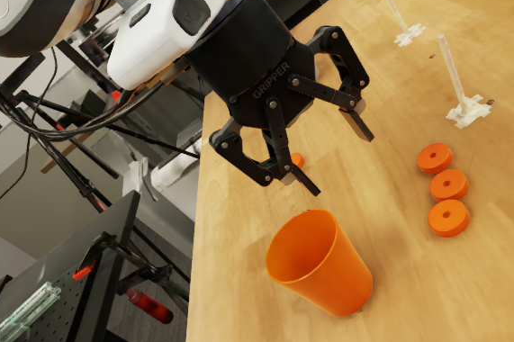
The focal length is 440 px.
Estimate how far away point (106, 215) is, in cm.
84.2
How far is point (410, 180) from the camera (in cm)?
48.4
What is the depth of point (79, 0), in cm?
29.1
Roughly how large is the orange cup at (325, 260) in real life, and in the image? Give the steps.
Physical size ~ 10.3 cm
Edge pixels: (277, 231), (372, 288)
Size in pixels = sqrt((372 - 277)**2 + (288 - 231)**2) = 111 px
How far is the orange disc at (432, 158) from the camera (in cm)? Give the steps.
Physical size ~ 3.6 cm
Edge pixels: (419, 166), (450, 150)
Size in pixels = sqrt((450 - 419)**2 + (166 - 150)**2) = 35 px
Distance = focal length * physical size / size in pixels = 440 * 3.6 / 35 = 45.3 cm
